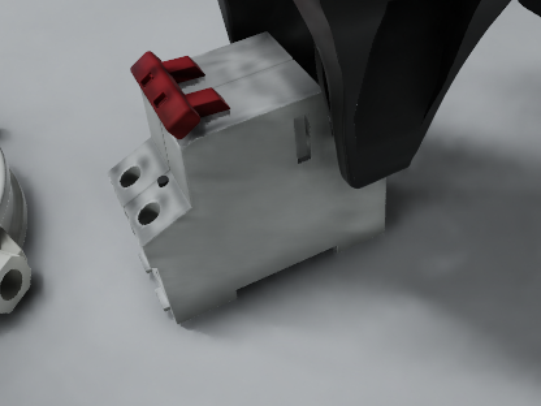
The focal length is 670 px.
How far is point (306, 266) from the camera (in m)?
0.21
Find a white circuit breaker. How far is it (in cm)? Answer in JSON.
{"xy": [236, 178], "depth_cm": 17.6}
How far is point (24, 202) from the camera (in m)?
0.24
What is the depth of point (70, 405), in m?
0.19
